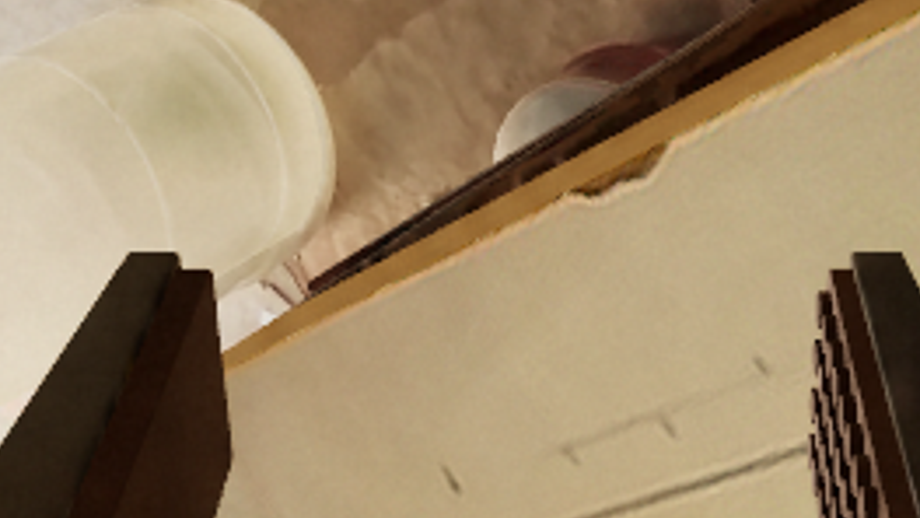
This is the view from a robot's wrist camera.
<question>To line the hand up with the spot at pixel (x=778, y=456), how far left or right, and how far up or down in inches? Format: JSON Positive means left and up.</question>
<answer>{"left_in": -1, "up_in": -2}</answer>
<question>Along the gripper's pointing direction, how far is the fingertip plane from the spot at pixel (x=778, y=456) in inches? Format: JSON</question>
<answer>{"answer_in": 3}</answer>
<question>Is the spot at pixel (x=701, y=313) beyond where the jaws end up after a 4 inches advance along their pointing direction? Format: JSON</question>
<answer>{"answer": false}</answer>
